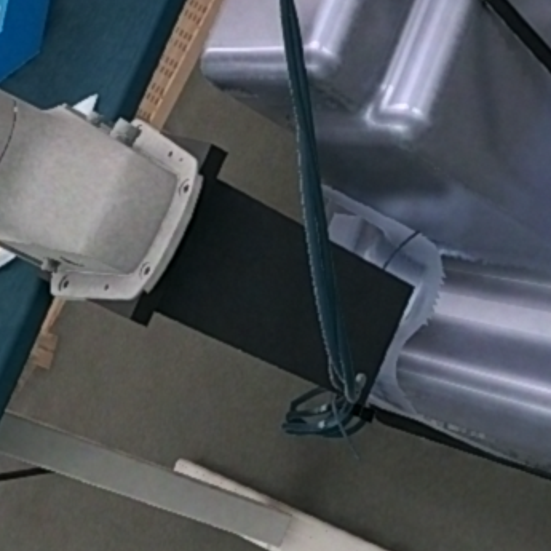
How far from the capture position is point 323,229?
106.5cm

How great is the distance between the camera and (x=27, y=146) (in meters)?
1.14

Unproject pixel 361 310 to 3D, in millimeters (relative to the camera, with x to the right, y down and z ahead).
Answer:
(91, 37, 1366)

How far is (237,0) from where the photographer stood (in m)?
1.18

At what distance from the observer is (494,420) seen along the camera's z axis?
4.194ft

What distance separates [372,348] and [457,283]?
0.377 ft

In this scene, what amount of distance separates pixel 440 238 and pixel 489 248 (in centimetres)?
7.0

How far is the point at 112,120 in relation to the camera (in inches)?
53.13

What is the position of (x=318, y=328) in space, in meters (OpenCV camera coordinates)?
(0.045, 0.054, 1.338)

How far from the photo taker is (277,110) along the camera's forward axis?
1.20m

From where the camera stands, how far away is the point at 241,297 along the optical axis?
1.28 meters

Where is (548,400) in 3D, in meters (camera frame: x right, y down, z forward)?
(0.256, 0.116, 1.208)

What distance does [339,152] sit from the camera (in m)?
1.17

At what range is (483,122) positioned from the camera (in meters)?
1.09

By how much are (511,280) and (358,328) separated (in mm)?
170
